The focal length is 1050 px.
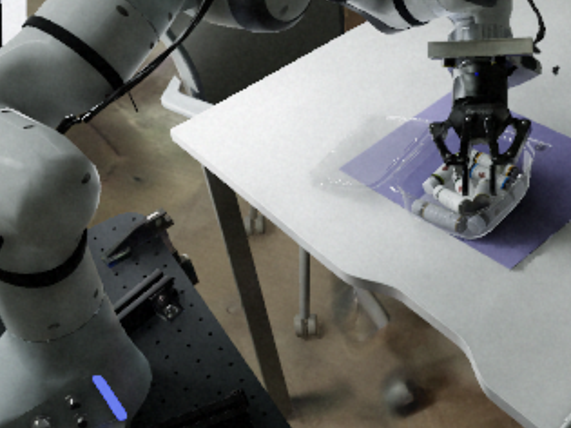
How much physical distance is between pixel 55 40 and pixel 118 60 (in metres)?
0.063

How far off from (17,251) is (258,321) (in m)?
1.035

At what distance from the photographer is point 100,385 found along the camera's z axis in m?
1.118

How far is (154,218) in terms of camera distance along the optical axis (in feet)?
4.665

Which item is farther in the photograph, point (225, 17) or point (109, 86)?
point (225, 17)

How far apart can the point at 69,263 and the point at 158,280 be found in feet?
1.050

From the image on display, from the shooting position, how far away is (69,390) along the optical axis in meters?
1.115

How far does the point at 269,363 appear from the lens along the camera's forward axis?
2.044m

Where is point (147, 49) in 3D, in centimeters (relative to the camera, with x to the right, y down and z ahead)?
(-13.6, -16.2, 103.1)

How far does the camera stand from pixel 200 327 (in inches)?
51.21

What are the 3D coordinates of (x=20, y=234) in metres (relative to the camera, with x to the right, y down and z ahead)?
(-0.232, 0.018, 0.920)

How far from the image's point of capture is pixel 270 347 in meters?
2.024

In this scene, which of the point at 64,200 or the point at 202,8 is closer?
the point at 64,200

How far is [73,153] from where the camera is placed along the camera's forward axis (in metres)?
0.930

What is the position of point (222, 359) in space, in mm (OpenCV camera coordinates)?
(-76, 174, 1254)

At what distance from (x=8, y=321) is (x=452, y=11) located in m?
0.704

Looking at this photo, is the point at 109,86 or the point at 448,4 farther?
the point at 448,4

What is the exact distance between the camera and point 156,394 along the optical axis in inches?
48.63

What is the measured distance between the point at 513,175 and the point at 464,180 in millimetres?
100

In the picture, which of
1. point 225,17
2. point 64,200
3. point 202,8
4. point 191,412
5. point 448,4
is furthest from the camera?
point 448,4

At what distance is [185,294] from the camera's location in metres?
1.349

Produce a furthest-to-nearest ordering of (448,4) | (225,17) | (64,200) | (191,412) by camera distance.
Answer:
(448,4) → (191,412) → (225,17) → (64,200)
